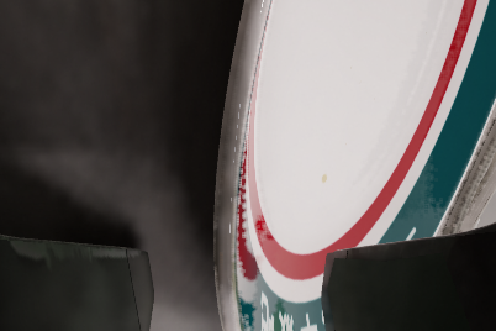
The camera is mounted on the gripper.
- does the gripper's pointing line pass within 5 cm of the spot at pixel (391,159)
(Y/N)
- N
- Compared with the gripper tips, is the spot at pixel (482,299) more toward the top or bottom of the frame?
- bottom
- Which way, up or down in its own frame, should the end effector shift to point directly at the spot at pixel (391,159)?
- down
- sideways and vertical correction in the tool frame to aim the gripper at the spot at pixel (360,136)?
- 3.8 cm to the right, 2.3 cm down
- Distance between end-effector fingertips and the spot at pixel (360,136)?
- 8.6 cm
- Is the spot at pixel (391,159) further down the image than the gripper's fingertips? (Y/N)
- N
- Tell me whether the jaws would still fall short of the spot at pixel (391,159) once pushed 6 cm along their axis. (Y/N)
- Y
